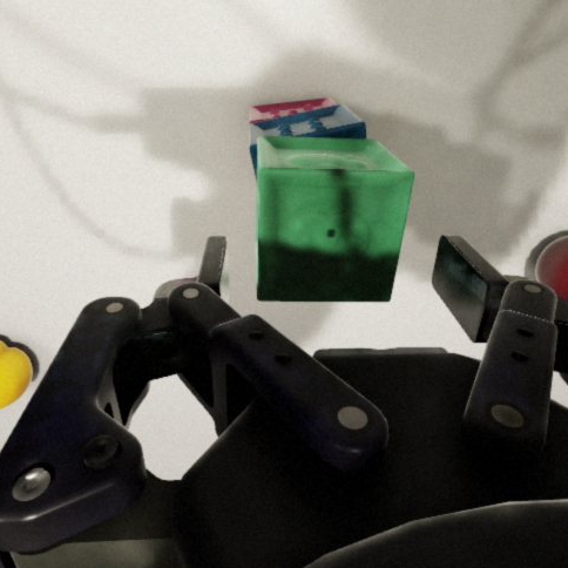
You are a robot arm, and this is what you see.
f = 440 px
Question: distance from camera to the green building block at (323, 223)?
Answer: 160 mm

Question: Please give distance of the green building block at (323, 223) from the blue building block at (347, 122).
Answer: 73 mm

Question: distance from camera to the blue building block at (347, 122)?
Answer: 206 mm

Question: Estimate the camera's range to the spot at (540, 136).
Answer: 311 mm

